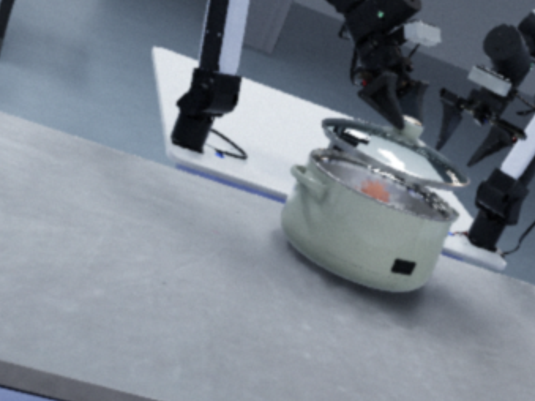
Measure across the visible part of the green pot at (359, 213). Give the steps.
Real size: about 23.9 cm
Opposite edges: (290, 191), (439, 255)
Apparent size = sqrt((439 - 290)^2 + (255 - 191)^2) = 162 px
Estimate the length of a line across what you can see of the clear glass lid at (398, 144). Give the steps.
Real size: about 20.5 cm
Opposite edges: (332, 118), (460, 169)
Apparent size = sqrt((460 - 332)^2 + (169 - 118)^2) = 138 px
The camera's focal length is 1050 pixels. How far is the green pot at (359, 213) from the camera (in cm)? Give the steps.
Depth = focal length * real size / apparent size = 1050 * 23.9 / 162 = 154.9 cm
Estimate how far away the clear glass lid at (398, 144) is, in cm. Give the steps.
Depth = focal length * real size / apparent size = 1050 * 20.5 / 138 = 156.0 cm
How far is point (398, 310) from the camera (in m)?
1.502
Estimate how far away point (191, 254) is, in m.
1.374
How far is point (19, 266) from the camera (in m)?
1.137
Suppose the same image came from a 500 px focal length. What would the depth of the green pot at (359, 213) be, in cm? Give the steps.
Depth = focal length * real size / apparent size = 500 * 23.9 / 162 = 73.8 cm
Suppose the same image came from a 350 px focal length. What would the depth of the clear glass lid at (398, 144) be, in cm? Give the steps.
Depth = focal length * real size / apparent size = 350 * 20.5 / 138 = 52.0 cm
